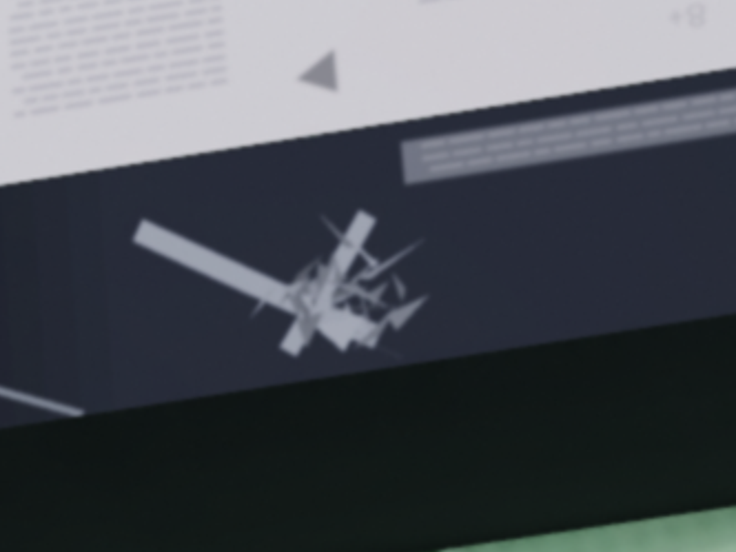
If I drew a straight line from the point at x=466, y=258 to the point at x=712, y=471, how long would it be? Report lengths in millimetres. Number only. 104
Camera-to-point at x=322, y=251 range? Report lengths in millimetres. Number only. 943
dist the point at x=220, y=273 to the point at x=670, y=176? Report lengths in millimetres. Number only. 89
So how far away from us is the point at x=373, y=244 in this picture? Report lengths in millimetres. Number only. 941
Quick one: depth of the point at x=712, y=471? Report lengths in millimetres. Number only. 1015
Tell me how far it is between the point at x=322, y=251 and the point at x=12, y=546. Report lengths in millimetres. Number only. 119
